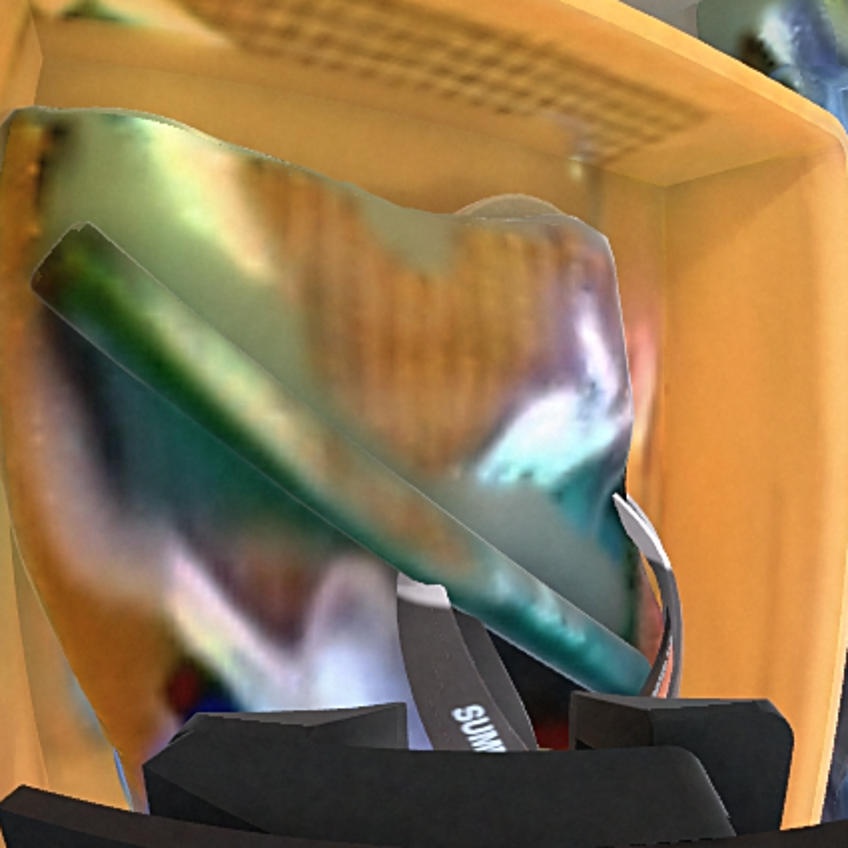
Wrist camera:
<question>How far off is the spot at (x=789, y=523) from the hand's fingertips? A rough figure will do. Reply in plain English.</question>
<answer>15 centimetres from the fingertips.</answer>
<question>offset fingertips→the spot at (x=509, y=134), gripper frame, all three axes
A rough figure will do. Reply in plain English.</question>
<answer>Shift 1 centimetre to the right, 17 centimetres up and 8 centimetres forward.</answer>
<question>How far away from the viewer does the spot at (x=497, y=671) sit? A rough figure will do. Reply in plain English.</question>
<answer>18 centimetres.</answer>
